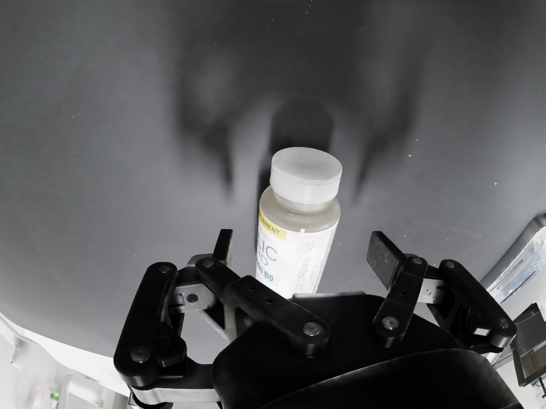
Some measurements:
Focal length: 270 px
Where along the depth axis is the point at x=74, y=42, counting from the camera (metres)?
0.109 m

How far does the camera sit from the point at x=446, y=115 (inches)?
6.2 in

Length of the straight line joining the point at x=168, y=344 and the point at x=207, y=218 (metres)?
0.136 m

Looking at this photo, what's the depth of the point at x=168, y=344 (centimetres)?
6.6 cm

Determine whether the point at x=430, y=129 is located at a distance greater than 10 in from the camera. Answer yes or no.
No

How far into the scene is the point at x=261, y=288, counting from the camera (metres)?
0.090 m

